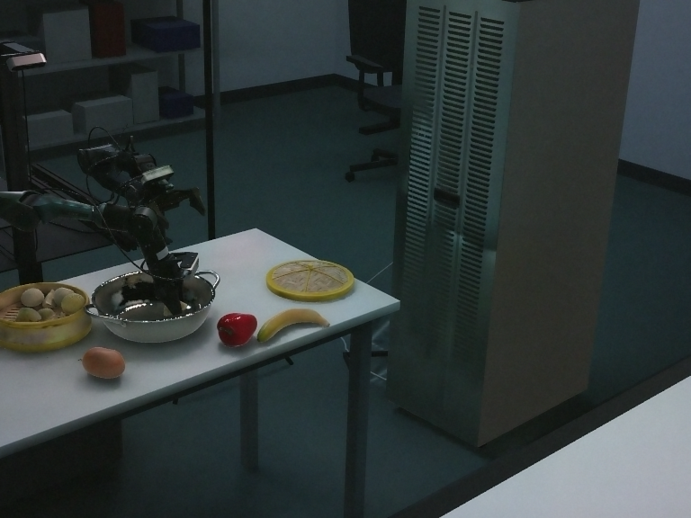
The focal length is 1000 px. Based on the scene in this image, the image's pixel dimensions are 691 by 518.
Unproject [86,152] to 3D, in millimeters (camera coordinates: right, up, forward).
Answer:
(-717, 296, 2787)

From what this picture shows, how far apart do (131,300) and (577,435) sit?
1.61m

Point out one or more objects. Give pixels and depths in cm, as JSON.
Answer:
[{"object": "red bell pepper", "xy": [236, 336], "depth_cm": 219.4}, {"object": "yellow rimmed lid", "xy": [332, 277], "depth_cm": 250.3}, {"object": "yellow banana", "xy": [273, 326], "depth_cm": 225.2}, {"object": "potato", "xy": [102, 361], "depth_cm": 204.6}]

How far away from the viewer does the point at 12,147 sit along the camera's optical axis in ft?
8.14

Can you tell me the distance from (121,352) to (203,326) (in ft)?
0.68

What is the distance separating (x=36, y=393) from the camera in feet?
6.61

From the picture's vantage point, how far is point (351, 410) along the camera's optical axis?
2.57 meters

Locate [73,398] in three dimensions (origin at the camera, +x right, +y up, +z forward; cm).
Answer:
(-54.2, -27.9, 200.2)

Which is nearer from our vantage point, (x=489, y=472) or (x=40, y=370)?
(x=40, y=370)

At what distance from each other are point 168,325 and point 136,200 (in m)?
0.55

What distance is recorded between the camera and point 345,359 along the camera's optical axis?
3678 millimetres

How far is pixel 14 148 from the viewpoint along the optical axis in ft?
8.17

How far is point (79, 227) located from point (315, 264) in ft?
2.45

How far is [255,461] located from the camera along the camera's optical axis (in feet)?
10.07

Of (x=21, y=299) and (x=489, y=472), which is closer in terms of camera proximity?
(x=21, y=299)

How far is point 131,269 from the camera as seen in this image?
2581 millimetres

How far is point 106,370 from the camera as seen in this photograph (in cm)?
204.3
